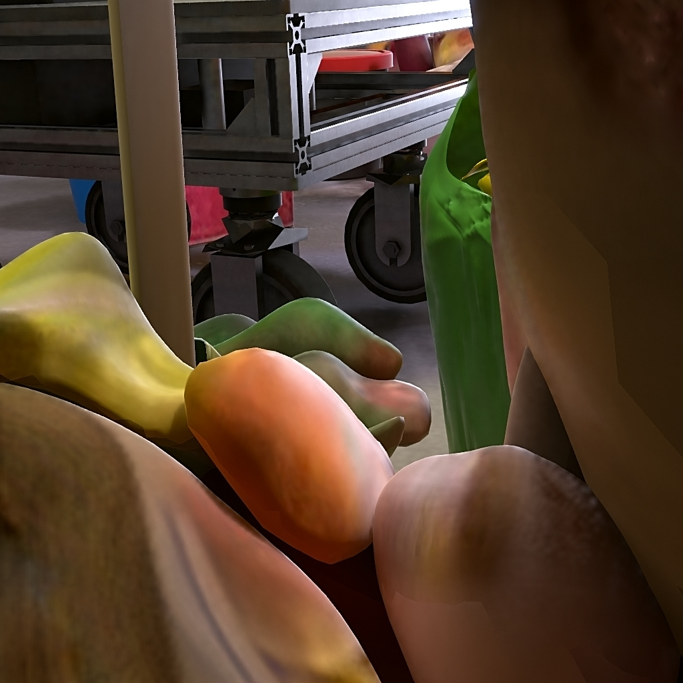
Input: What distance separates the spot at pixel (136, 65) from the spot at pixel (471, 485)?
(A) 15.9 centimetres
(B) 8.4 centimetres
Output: (A) 15.9 centimetres
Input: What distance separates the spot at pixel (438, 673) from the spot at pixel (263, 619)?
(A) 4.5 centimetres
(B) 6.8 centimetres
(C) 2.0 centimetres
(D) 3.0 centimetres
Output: (A) 4.5 centimetres
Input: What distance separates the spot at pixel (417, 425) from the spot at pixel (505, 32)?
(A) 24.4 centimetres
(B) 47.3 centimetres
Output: (A) 24.4 centimetres
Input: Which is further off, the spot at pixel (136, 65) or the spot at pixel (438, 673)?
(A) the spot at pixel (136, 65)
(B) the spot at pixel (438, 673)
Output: (A) the spot at pixel (136, 65)
